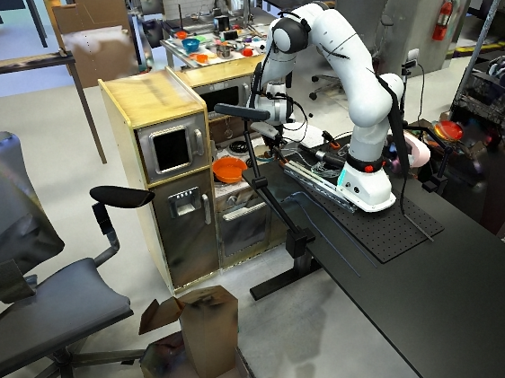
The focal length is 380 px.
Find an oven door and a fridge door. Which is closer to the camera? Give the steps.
Oven door: pixel (249, 224), depth ≈ 193.4 cm
Fridge door: pixel (194, 221), depth ≈ 169.6 cm
Comparison: 169.6 < 193.4
Closer: fridge door
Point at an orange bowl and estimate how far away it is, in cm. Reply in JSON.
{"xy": [232, 174], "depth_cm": 176.6}
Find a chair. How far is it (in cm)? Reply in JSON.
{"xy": [24, 331], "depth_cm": 123.9}
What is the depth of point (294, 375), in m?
1.679
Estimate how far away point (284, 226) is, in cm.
212.0
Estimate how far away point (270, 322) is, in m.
1.864
